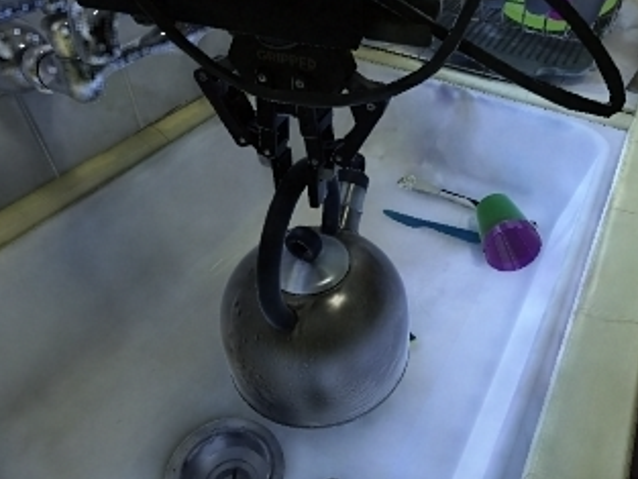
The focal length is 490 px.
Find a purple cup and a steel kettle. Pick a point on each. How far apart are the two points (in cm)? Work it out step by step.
Purple cup: at (504, 247), depth ≈ 72.2 cm
Steel kettle: at (327, 374), depth ≈ 41.4 cm
Gap in the image plane ≈ 25.3 cm
Depth gap = 72.2 - 41.4 = 30.8 cm
Straight-line distance = √(gap in the image plane² + depth gap²) = √(25.3² + 30.8²) = 39.9 cm
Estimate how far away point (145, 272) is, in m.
0.581
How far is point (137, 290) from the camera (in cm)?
57.5
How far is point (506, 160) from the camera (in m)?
0.758
